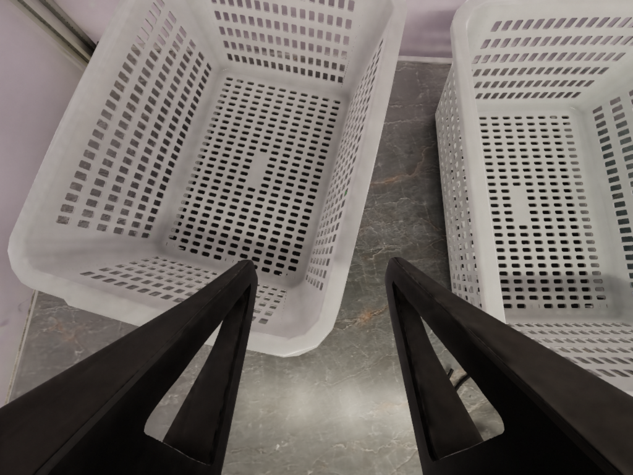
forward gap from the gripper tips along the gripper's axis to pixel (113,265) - 7.9cm
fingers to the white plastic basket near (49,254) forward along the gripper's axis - 6.4cm
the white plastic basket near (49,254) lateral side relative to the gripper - left
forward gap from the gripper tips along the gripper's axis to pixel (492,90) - 25.4cm
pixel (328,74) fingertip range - 29.2cm
